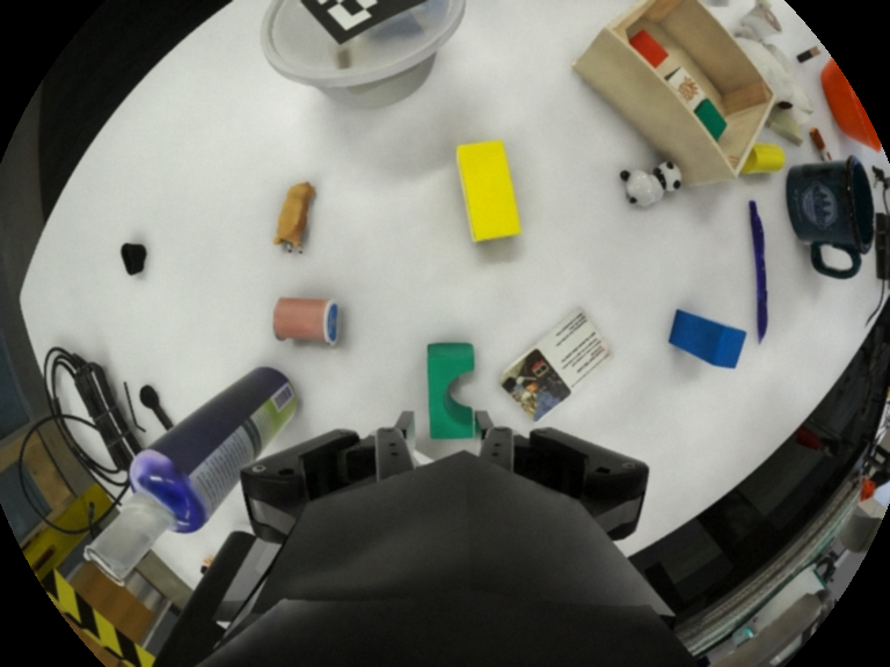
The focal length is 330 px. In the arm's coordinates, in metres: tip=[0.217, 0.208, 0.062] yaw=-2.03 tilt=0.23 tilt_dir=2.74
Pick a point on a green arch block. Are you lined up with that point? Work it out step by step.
Green arch block: pixel (442, 417)
Where the gripper would land: (444, 407)
Error right in the image ≈ -0.001 m
Error up in the image ≈ -0.008 m
Image right, in the arm's axes = (cos(yaw), sin(yaw)) = (cos(-2.03), sin(-2.03)) = (-0.443, -0.896)
Image up, in the arm's axes = (-sin(yaw), cos(yaw)) = (0.896, -0.443)
Move = error right · image right + error up · image up = -0.001 · (-0.443, -0.896) + (-0.008) · (0.896, -0.443) = (-0.007, 0.004) m
New position = tip + move = (0.217, 0.208) + (-0.007, 0.004) = (0.210, 0.212) m
Distance to move = √((-0.007)² + 0.004²) = 0.008 m
Lined up (within 0.02 m)? 0.008 < 0.02, so yes
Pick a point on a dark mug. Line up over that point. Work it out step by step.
Dark mug: pixel (801, 232)
Where the gripper would land: (444, 407)
Error right in the image ≈ 0.392 m
Error up in the image ≈ 0.160 m
Image right, in the arm's axes = (cos(yaw), sin(yaw)) = (cos(-2.03), sin(-2.03)) = (-0.443, -0.896)
Image up, in the arm's axes = (-sin(yaw), cos(yaw)) = (0.896, -0.443)
Move = error right · image right + error up · image up = 0.392 · (-0.443, -0.896) + 0.160 · (0.896, -0.443) = (-0.030, -0.422) m
New position = tip + move = (0.217, 0.208) + (-0.030, -0.422) = (0.187, -0.214) m
Distance to move = √((-0.030)² + (-0.422)²) = 0.423 m
Lined up before the move (within 0.02 m)? 0.423 ≥ 0.02, so no
